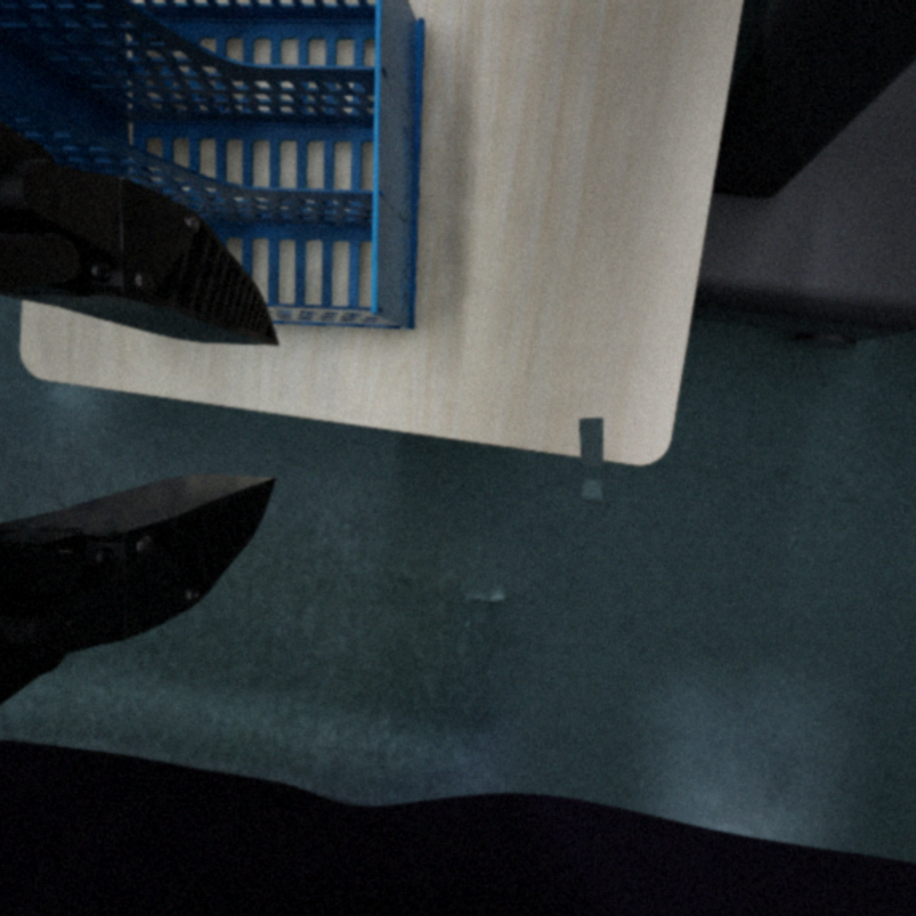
Does the surface at (602, 106) lie on the left-hand or right-hand side of the gripper? -> right
left or right of the jaws: the surface at (104, 29) -> left
Could you work out how far sideways the hand needs to shift to line up with the surface at (487, 292)? No need to be exact. -> 0.03 meters right
How far does the hand have to reach forward to get level with the surface at (487, 292)? No need to be exact. -> about 0.34 meters
Is moving up or moving down in the wrist cam view what aims the gripper at the surface at (602, 106)? -> up
Along the approach axis only, how far from the fingertips to the surface at (104, 29)? No need to be exact. -> about 0.21 meters
0.47 meters forward along the gripper axis — would that still leave it short of the surface at (602, 106)? (Y/N) -> N
